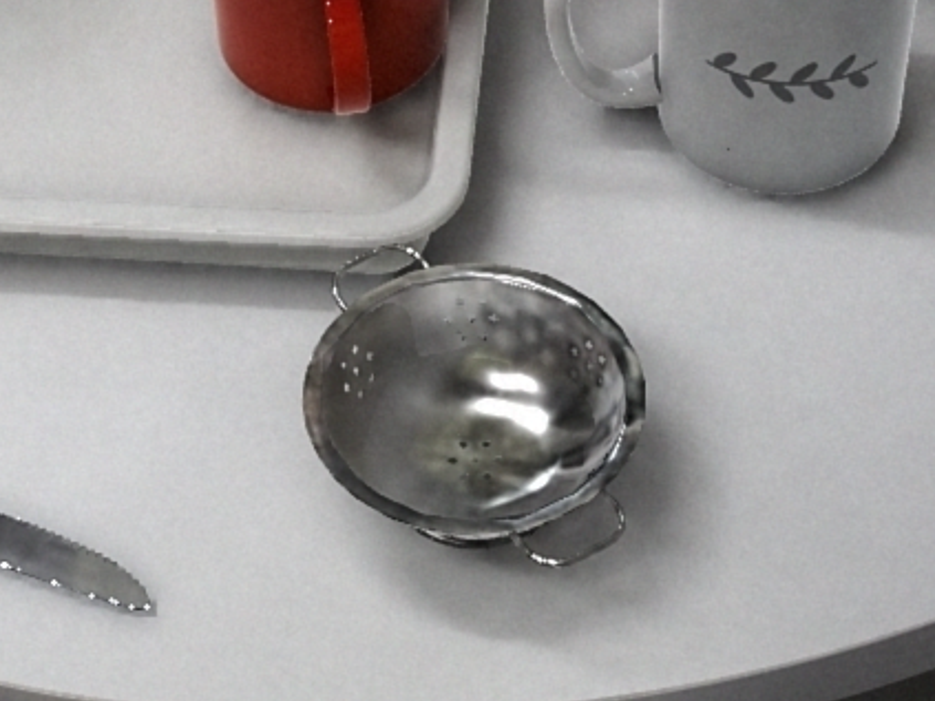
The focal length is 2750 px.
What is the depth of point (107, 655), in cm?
81.1
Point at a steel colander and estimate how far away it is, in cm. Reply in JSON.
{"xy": [427, 368], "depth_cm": 85.4}
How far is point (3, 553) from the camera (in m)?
0.834
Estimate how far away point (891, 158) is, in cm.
91.6
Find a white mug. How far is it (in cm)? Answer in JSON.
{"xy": [772, 16], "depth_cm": 84.8}
